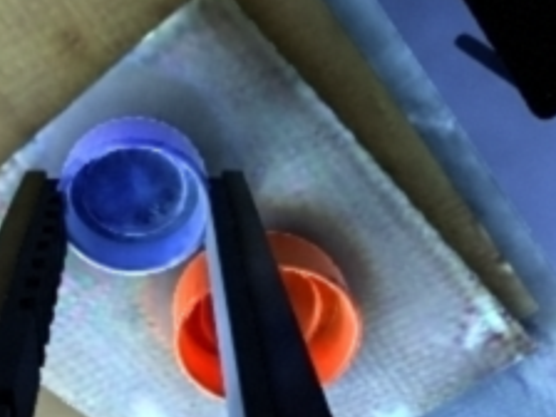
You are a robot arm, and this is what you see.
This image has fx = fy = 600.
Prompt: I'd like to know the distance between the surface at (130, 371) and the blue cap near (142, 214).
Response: The actual distance between the surface at (130, 371) and the blue cap near (142, 214) is close to 5.2 cm.

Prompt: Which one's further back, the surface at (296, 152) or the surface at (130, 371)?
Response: Ranking the surface at (296, 152) and the surface at (130, 371) by depth, the farther comes out as the surface at (130, 371).

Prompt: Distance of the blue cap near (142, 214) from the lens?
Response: From the lens, the blue cap near (142, 214) is about 10.8 cm away.

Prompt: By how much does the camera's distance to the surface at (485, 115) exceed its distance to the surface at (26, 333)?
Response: Along the depth axis, the surface at (485, 115) lies beyond the surface at (26, 333) by 93.7 cm.

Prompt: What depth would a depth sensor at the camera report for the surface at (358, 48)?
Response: From the lens, the surface at (358, 48) is about 11.6 cm away.

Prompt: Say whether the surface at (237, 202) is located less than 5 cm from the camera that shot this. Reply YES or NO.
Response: NO

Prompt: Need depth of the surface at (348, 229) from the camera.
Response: Seen from the camera, the surface at (348, 229) lies at a depth of 13.3 cm.

